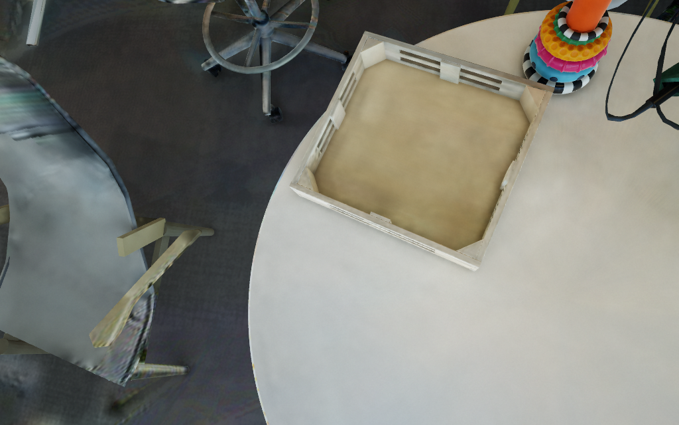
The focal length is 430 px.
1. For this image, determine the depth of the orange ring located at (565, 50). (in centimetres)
57.6 cm
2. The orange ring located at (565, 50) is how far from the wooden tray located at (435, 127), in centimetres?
20.3 cm
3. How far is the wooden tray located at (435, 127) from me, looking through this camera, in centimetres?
68.6 cm
